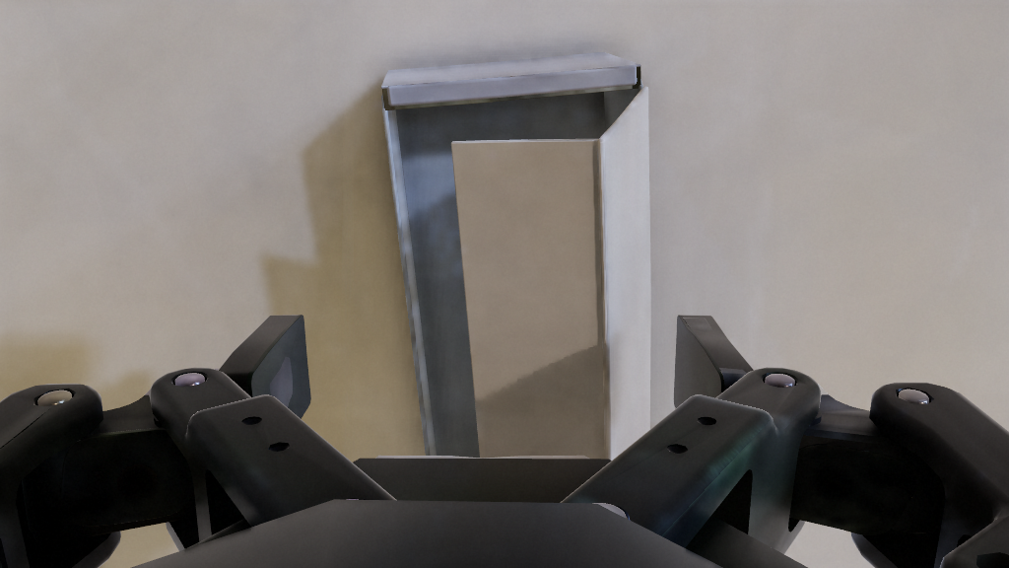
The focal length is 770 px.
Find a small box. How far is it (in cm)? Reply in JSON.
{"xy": [512, 202], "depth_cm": 17.2}
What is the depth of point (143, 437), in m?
0.117
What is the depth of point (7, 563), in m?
0.098
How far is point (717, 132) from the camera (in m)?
0.286
